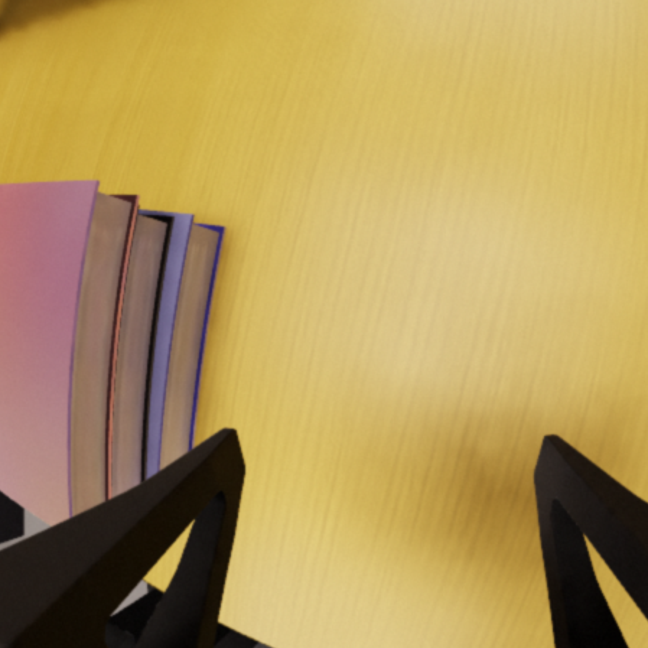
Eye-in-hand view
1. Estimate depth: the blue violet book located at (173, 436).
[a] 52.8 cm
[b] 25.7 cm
b
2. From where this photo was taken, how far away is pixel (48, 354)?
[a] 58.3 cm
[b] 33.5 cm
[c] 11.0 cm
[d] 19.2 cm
d
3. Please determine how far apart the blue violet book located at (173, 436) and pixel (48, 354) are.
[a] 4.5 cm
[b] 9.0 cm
b
